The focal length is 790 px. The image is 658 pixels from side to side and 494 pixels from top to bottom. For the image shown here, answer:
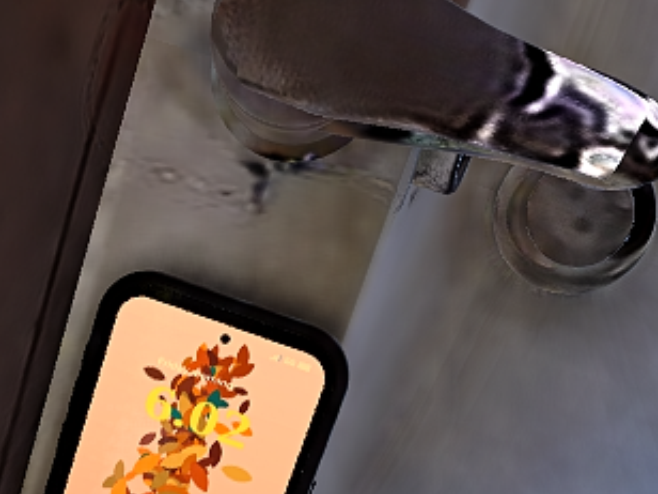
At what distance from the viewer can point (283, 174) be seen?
0.845ft

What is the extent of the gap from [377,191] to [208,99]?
0.199ft

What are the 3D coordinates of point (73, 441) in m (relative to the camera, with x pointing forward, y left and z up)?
(0.247, 0.085, -0.064)

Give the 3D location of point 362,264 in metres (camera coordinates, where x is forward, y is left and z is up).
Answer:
(0.258, -0.009, -0.006)

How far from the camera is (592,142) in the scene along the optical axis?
0.166m

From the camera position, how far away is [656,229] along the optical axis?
15.29 inches

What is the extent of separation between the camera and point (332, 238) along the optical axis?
25.7cm

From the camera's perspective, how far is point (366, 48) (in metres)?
0.170

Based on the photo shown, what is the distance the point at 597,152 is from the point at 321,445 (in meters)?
0.122

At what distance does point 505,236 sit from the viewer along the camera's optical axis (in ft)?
1.256

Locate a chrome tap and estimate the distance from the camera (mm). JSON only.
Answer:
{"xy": [293, 20], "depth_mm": 174}

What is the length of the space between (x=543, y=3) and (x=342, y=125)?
187 millimetres

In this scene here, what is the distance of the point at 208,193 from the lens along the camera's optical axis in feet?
0.848

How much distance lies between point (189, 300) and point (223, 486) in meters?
0.061

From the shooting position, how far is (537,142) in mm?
166
